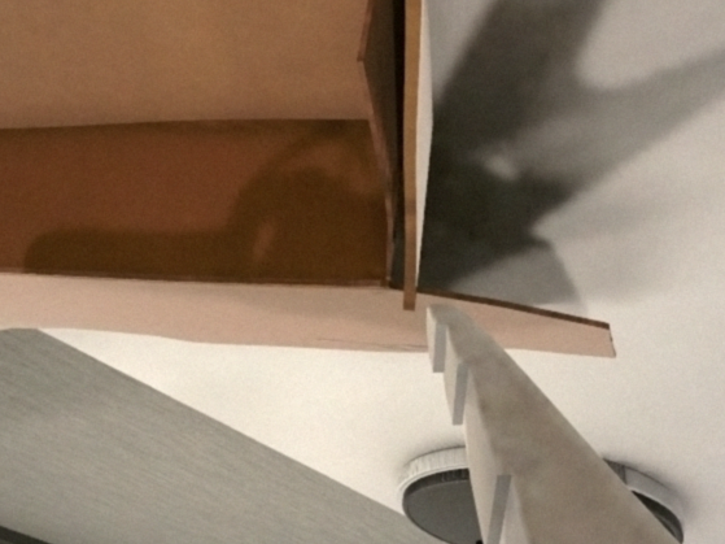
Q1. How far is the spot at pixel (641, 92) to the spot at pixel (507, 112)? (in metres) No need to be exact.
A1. 0.04 m

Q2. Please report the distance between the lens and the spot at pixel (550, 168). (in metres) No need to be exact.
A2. 0.20 m

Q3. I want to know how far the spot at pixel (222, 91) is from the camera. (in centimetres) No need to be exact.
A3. 19 cm

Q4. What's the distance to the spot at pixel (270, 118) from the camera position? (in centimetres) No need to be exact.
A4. 20 cm

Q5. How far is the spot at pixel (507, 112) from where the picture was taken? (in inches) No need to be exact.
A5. 7 in

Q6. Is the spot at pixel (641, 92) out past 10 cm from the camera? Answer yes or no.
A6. yes

